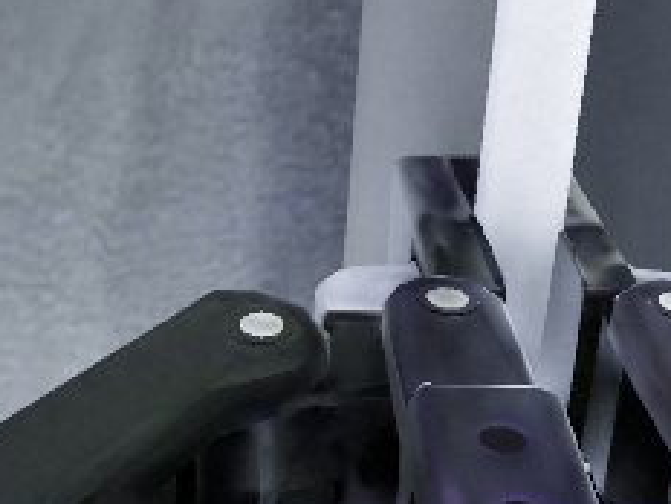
Give the depth of the spot at pixel 172,395 relative to the camera. I need it in cm. 10.9cm.
Camera-to-spot at pixel 229,308 range, in cm? 12.3cm.
Which sits further from the lens, the spot at pixel 469,270 or the spot at pixel 279,427? The spot at pixel 469,270.
How far from the spot at pixel 50,97 is the spot at pixel 360,314, in cm? 11.5cm.
what is distance of the spot at pixel 203,99 to the camera
I need it in cm. 25.0cm.
how far the spot at pixel 172,395 from the spot at pixel 229,308
I need it in cm. 1.5cm.
Give me the range from the camera to the spot at pixel 50,97. I need it in cm. 23.1cm.
What's the z-distance of the spot at pixel 360,314 from the camera, in cm? 13.5cm.
